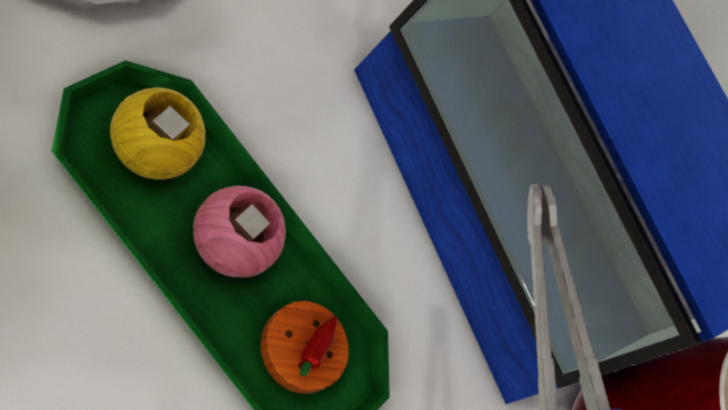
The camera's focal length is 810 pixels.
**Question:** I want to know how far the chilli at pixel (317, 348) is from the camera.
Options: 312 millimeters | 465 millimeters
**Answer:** 312 millimeters

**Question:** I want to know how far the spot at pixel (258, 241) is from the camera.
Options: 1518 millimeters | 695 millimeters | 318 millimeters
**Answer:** 318 millimeters

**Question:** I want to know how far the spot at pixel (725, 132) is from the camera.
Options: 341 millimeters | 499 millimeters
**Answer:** 341 millimeters

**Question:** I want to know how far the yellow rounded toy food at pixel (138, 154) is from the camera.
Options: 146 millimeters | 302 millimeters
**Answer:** 302 millimeters

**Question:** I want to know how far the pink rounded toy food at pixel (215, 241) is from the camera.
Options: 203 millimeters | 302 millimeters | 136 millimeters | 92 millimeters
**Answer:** 302 millimeters

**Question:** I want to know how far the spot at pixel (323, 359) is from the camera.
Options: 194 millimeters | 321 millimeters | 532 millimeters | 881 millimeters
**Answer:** 321 millimeters

